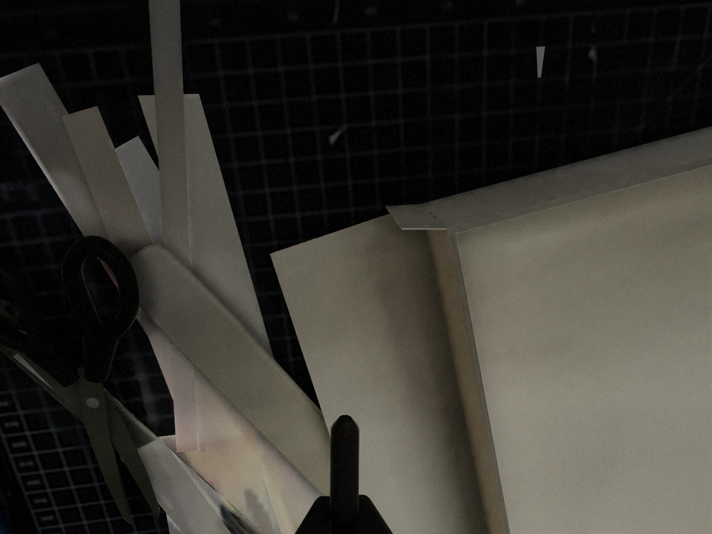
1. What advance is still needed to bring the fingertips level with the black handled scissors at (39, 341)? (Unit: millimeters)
76
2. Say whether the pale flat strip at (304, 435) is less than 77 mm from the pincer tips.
no
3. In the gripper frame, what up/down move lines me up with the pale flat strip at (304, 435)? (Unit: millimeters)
down 39
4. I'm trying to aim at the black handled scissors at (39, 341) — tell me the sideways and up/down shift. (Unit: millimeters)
left 108 / up 11
